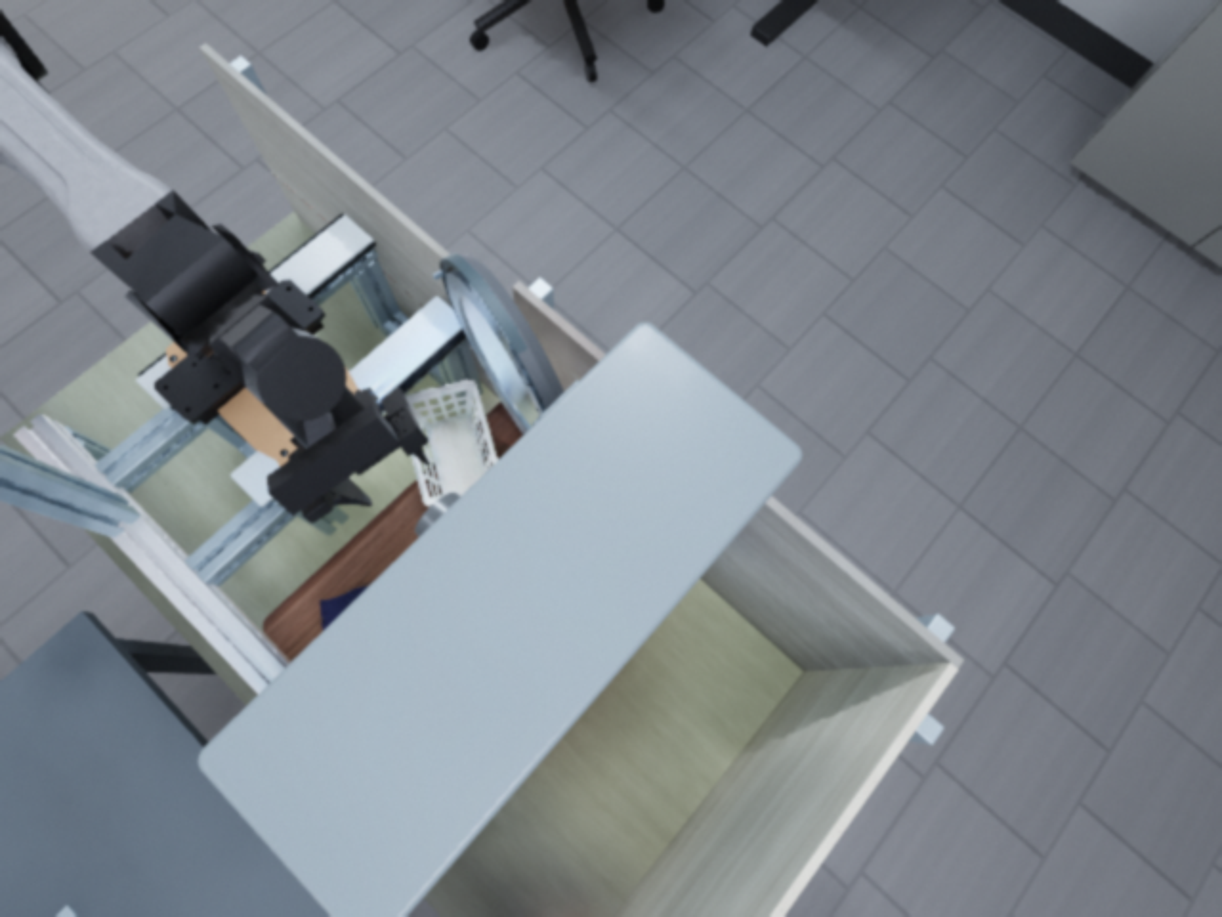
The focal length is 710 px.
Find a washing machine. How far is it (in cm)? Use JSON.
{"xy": [455, 684], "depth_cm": 40.9}
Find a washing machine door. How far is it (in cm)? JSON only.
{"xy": [522, 398], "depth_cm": 77.0}
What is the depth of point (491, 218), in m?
2.072
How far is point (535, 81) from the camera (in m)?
2.232
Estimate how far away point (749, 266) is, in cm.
206.9
